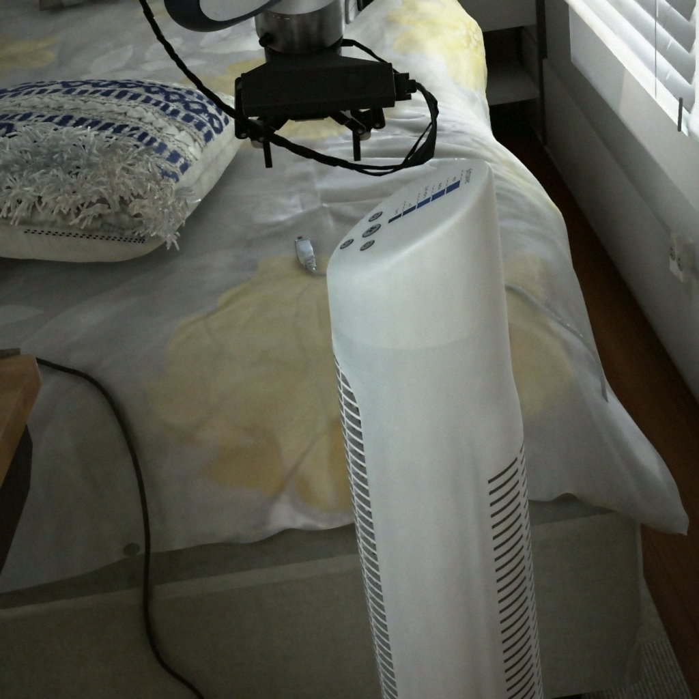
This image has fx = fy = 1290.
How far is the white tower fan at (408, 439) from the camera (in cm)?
95.8
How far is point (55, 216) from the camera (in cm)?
145.5
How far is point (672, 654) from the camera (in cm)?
180.0
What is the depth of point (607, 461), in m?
1.380
